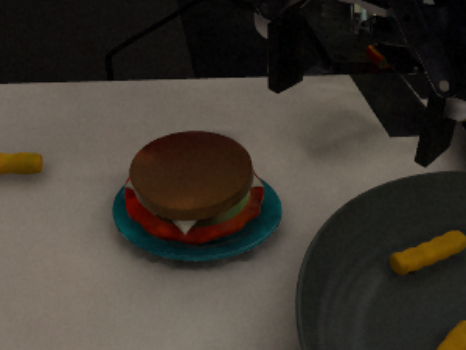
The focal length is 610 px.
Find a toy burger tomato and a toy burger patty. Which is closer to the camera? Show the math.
Toy burger tomato: pixel (257, 196), depth ≈ 36.3 cm
Toy burger patty: pixel (202, 189), depth ≈ 33.0 cm
Compare the depths: 33.0 < 36.3
Answer: toy burger patty
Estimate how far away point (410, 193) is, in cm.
37.0
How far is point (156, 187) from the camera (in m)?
0.328
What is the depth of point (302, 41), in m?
0.313
